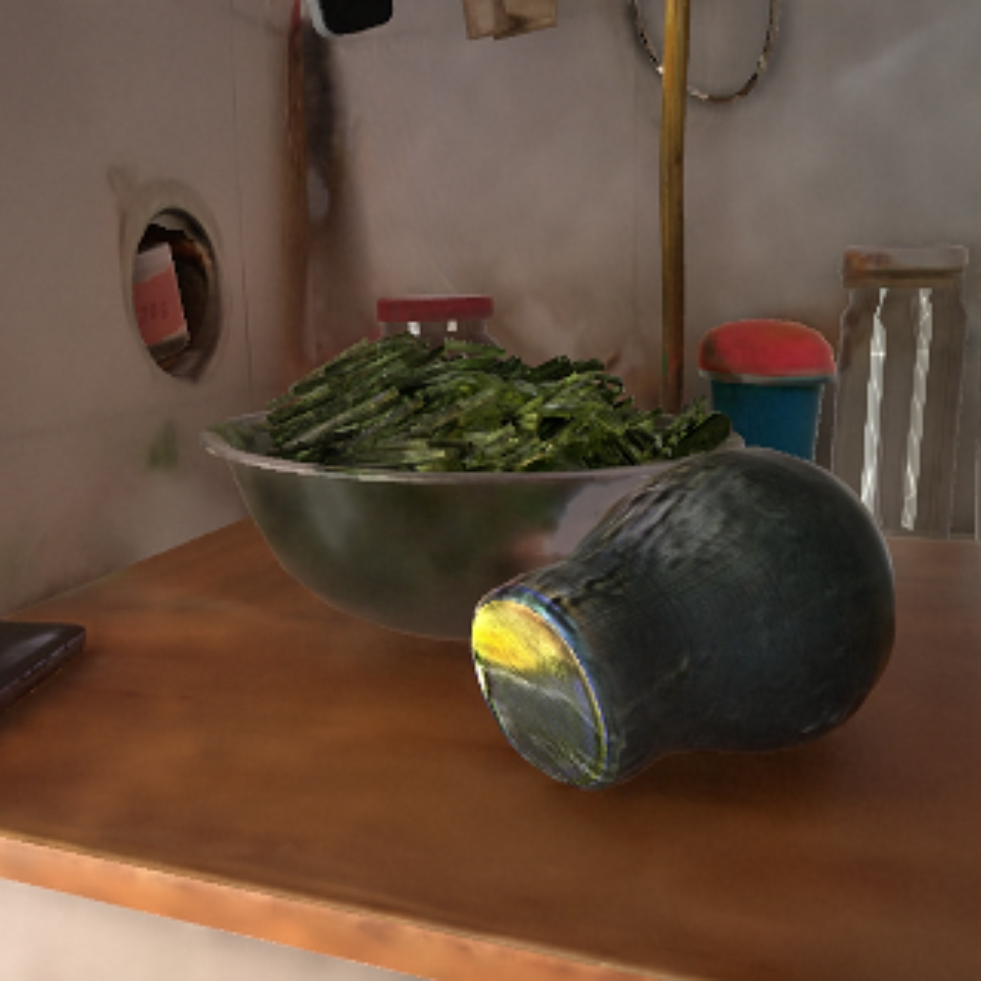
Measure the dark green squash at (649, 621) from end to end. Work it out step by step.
Physical span ≈ 12.5 cm
Opposite edges: (472, 659), (893, 570)
Span in pixels = √((893 - 472)² + (659 - 570)²) = 430 px
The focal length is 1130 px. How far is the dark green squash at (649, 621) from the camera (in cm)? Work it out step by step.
Depth = focal length · physical span / span in pixels = 1130 · 12.5 / 430 = 32.8 cm
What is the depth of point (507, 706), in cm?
34.5
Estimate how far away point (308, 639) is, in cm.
48.1
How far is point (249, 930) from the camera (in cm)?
28.8
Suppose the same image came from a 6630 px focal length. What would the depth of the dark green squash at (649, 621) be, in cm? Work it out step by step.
Depth = focal length · physical span / span in pixels = 6630 · 12.5 / 430 = 192.7 cm
